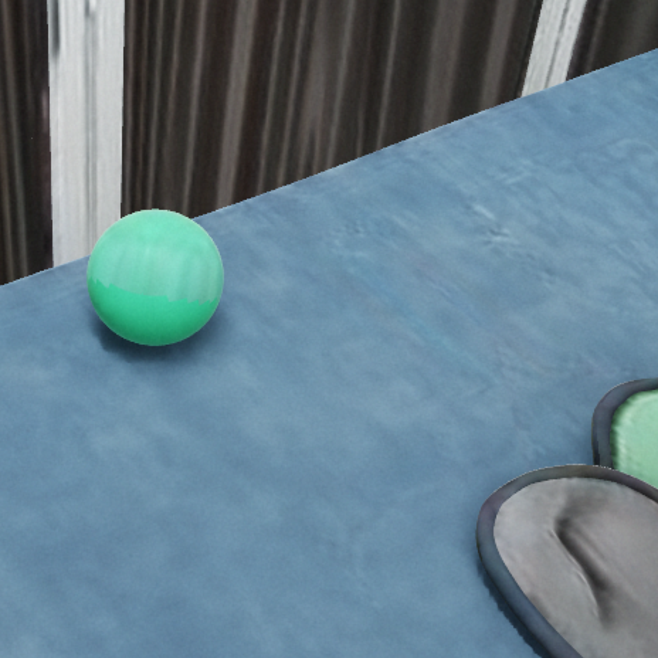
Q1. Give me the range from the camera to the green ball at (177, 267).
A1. about 62.5 cm

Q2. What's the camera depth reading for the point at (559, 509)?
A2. about 59.4 cm

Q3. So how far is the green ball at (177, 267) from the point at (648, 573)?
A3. about 23.9 cm

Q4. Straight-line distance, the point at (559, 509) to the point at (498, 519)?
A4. about 2.7 cm

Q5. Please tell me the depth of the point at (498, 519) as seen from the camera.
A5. about 59.0 cm

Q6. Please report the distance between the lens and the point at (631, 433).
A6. about 62.8 cm

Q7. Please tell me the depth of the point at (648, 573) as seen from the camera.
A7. about 56.3 cm

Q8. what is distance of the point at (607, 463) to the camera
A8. about 61.6 cm

